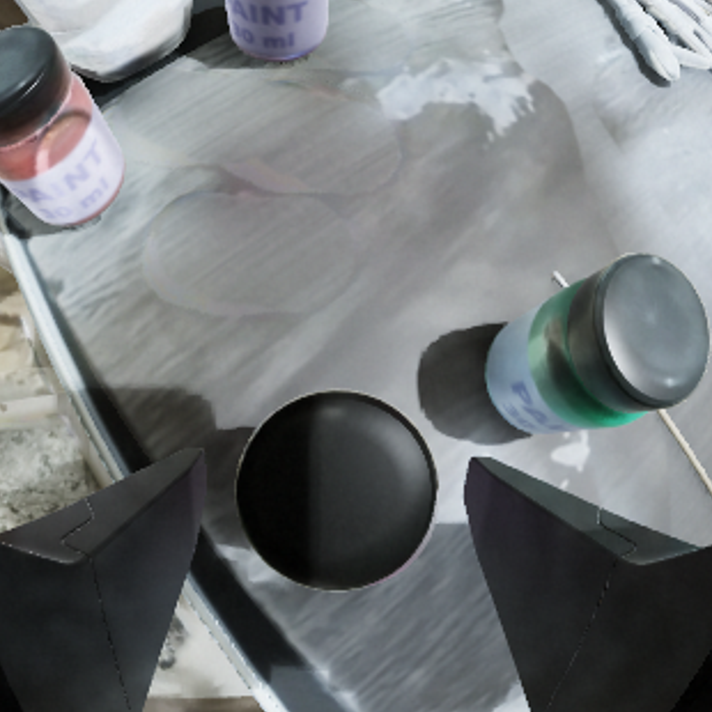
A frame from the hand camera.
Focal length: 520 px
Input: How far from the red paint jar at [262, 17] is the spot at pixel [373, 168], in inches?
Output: distance from the spot at pixel [373, 168] to the red paint jar at [262, 17] is roughly 2.4 inches
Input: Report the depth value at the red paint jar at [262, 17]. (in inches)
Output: Seen from the camera, the red paint jar at [262, 17] lies at a depth of 5.5 inches.
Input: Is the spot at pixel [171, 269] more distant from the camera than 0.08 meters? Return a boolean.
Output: true
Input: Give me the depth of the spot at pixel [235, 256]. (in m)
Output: The spot at pixel [235, 256] sits 0.150 meters from the camera.
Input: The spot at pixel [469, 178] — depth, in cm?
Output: Along the camera's viewing axis, the spot at pixel [469, 178] is 16.3 centimeters out.
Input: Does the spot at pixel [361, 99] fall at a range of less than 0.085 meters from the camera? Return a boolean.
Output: false
